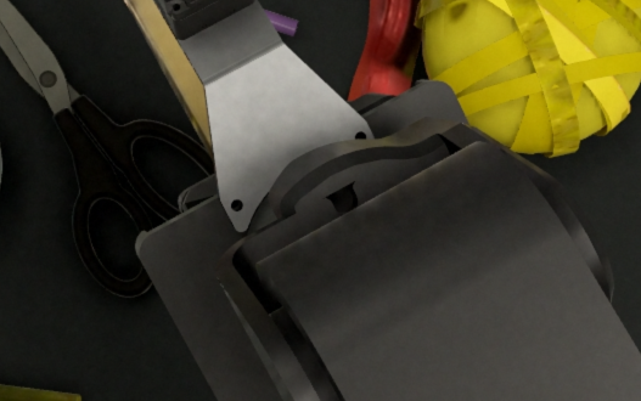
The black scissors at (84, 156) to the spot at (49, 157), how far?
Approximately 1.9 cm

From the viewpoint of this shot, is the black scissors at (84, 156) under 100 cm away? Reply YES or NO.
YES

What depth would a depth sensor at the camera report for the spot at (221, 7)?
Approximately 34.3 cm

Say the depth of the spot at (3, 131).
Approximately 52.3 cm

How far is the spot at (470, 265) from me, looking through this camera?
Approximately 25.9 cm

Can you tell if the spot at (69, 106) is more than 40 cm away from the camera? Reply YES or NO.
YES

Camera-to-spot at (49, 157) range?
Approximately 52.2 cm

